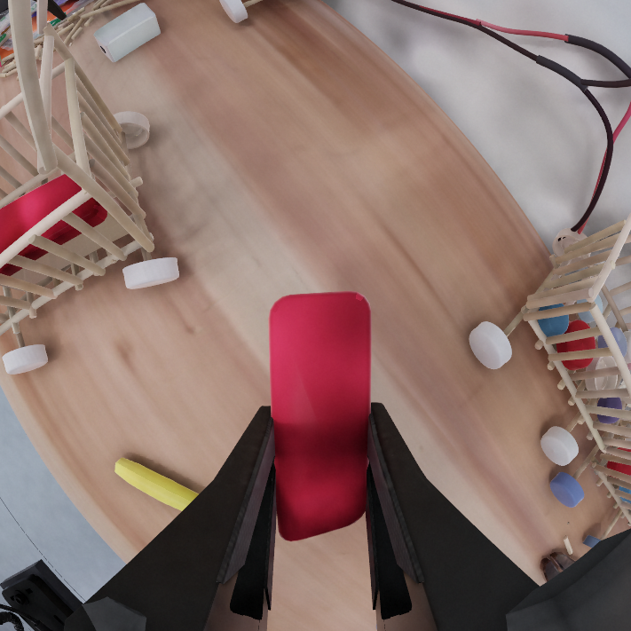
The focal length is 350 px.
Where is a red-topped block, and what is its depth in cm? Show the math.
Location: (327, 410)
Edges: (272, 417), (368, 415)
Apparent span = √((368 − 272)² + (417 − 415)²) = 96 px
True span ≈ 2.6 cm
Distance from the camera = focal length × true span ÷ apparent span = 350 × 2.6 ÷ 96 = 9.5 cm
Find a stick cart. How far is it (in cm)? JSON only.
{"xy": [114, 161], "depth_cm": 14.3}
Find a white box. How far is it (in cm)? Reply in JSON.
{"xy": [128, 27], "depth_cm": 18.7}
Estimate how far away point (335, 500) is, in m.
0.085
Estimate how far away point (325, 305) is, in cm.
9.0
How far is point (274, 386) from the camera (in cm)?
8.8
